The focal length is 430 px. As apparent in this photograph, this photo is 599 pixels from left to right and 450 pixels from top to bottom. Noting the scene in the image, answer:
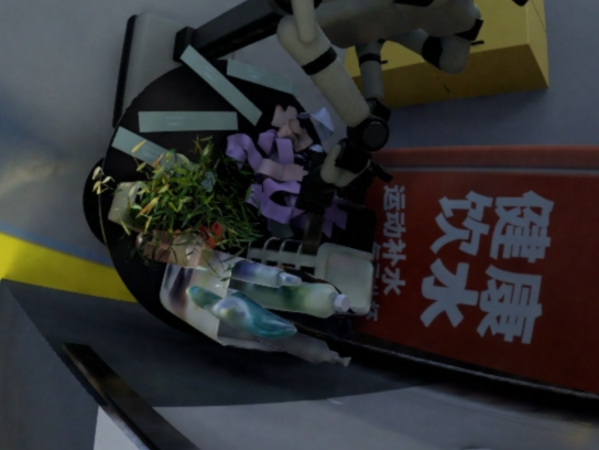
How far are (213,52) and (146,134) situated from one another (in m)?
0.653

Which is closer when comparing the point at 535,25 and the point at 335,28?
the point at 335,28

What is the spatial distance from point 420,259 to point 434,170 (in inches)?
10.70

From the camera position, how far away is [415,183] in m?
1.286

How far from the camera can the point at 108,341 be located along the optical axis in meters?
0.880

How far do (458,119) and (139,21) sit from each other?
1.815 meters

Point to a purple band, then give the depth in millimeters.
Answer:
(253,159), 1189 millimeters

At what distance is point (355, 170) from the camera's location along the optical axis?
2.635 ft

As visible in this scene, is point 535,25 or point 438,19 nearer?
point 438,19

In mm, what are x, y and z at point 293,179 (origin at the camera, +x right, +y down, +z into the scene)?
(-17, -127, 1203)

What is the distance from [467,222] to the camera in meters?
1.131

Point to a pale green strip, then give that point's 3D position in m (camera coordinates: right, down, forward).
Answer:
[260,73], at (-0.112, -0.444, 1.218)

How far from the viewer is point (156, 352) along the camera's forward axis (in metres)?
0.903

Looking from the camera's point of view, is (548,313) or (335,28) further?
(335,28)

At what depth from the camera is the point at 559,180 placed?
3.192ft

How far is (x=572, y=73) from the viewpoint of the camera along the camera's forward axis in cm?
194.8

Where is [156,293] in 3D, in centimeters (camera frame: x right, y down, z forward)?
(-34.8, 17.0, 101.7)

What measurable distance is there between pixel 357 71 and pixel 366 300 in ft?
5.839

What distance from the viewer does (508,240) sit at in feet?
3.391

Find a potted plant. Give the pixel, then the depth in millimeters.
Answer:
[135, 211], 879 millimeters
